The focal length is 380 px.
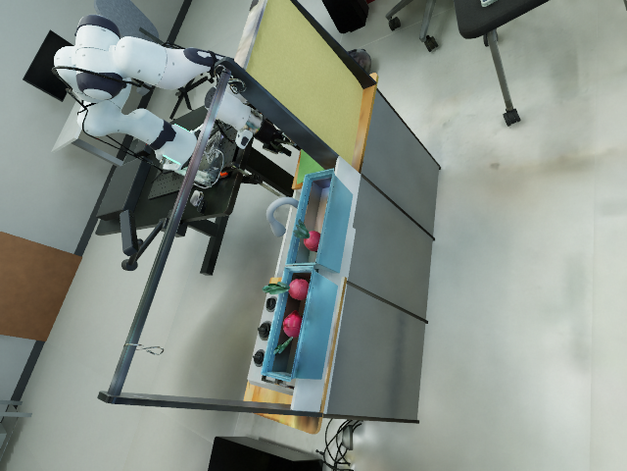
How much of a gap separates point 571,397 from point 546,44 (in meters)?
1.36

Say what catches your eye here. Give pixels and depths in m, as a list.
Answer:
- office chair (428, 44): 1.925 m
- red radish (301, 292): 0.905 m
- grey faucet (281, 229): 1.064 m

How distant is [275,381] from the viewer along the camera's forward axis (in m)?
1.01

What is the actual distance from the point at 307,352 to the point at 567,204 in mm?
1040

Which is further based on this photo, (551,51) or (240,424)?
(240,424)

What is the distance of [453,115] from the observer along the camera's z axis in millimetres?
1724

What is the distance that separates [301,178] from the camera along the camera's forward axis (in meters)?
1.31

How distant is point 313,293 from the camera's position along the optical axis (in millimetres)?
894

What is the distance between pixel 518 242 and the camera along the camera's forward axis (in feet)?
4.37

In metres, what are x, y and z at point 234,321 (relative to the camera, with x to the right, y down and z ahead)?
(-0.451, 0.490, 2.155)

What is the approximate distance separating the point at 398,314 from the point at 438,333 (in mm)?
237

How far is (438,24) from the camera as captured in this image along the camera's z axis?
2.01 metres

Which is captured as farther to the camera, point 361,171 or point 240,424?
point 240,424

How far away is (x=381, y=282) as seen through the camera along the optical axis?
1.20 meters

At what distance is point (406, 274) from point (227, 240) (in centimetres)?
148.6

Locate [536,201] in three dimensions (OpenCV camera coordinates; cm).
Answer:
(79.7, -12.1, 134.8)

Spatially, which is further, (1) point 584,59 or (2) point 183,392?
(2) point 183,392

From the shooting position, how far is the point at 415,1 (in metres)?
2.20
